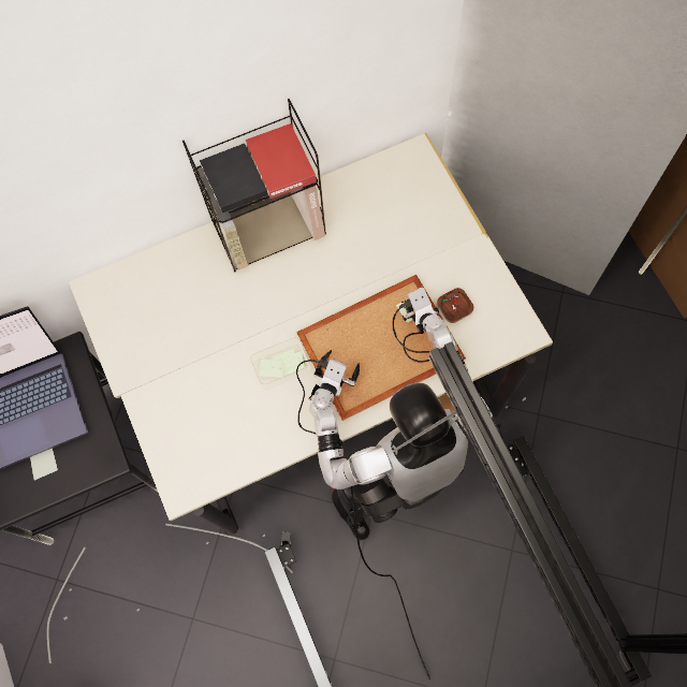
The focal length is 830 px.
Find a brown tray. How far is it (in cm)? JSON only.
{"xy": [465, 308], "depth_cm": 243.3}
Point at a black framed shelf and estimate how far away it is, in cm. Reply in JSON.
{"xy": [284, 227], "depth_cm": 254.4}
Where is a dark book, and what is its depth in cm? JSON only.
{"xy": [235, 189], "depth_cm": 222.2}
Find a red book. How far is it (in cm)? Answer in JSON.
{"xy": [284, 152], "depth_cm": 224.8}
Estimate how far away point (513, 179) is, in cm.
280.8
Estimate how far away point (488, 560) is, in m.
2.946
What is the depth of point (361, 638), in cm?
287.2
